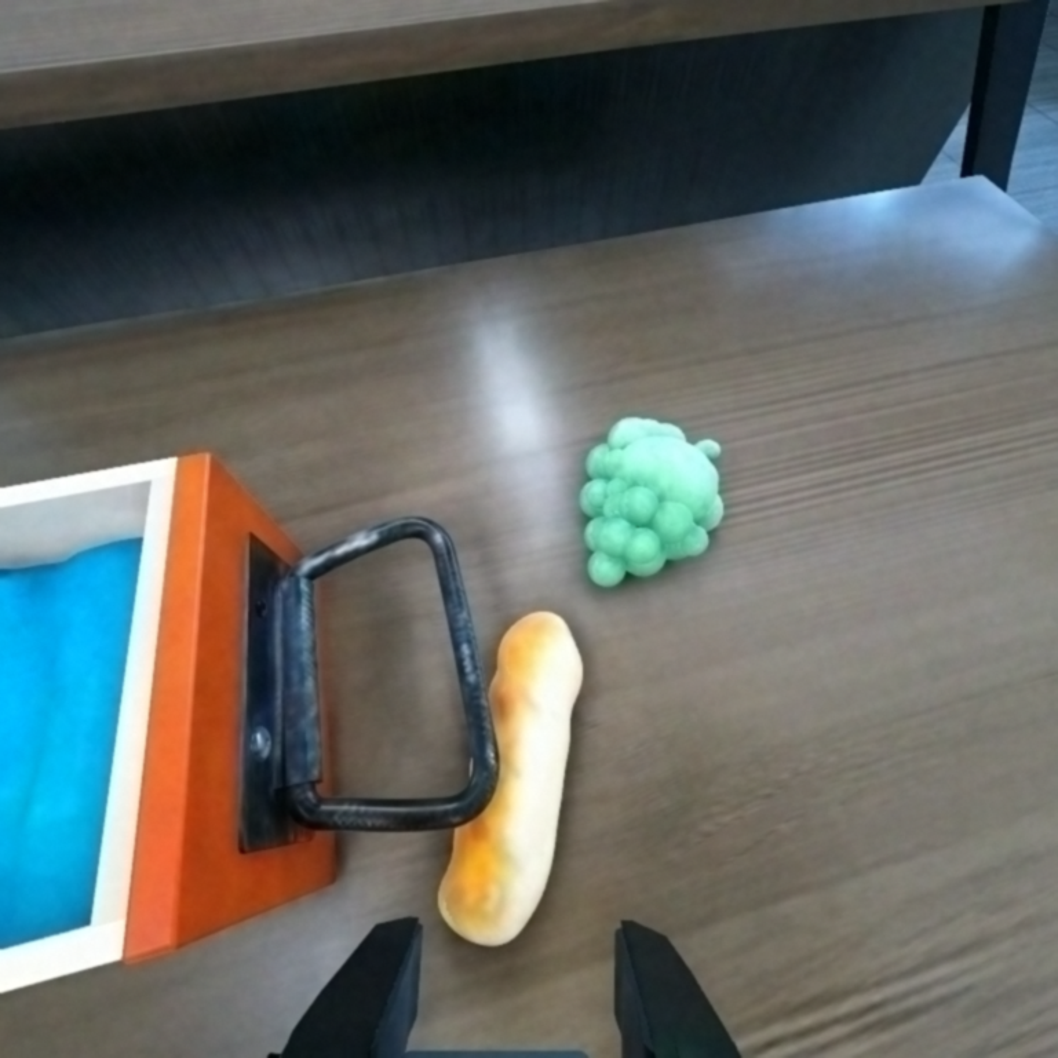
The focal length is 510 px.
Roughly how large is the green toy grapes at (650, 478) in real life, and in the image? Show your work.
Physical size ≈ 6.8 cm
Edges: (647, 418), (655, 572)
Size in pixels = sqrt((655 - 647)^2 + (572 - 418)^2) = 154 px
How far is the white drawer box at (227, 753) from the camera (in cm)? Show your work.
Physical size ≈ 11.8 cm
Edges: (175, 457), (257, 916)
Size in pixels = sqrt((257 - 175)^2 + (916 - 457)^2) = 466 px
Distance = focal length * physical size / size in pixels = 510 * 11.8 / 466 = 12.9 cm
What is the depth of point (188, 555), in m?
0.129
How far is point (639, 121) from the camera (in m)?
0.396
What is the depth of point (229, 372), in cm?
27.8
